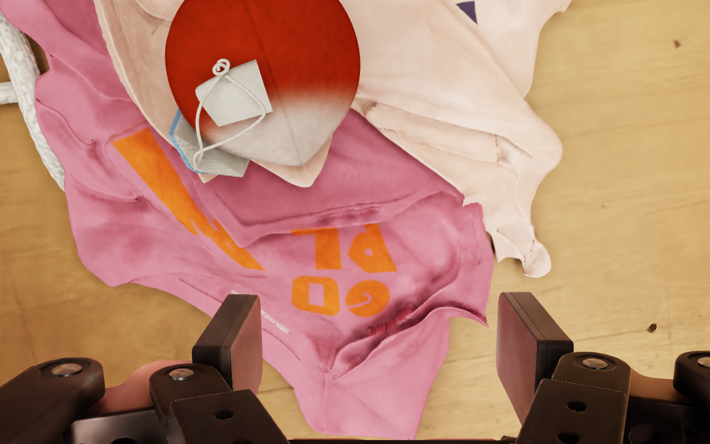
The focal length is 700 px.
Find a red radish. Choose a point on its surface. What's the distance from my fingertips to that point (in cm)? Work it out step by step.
Where the fingertips would meet: pixel (377, 324), depth ≈ 17.2 cm
Red radish: pixel (258, 70), depth ≈ 24.2 cm
Ahead = object depth - fingertip depth = 24.2 - 17.2 = 7.0 cm
Right of the fingertips ≈ -3.9 cm
Down from the fingertips ≈ -7.8 cm
Straight-line distance = sqrt(ahead^2 + right^2 + down^2) = sqrt(7.0^2 + (-3.9)^2 + (-7.8)^2) = 11.2 cm
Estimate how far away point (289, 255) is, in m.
0.329
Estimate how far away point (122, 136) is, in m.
0.330
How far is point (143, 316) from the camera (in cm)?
40.0
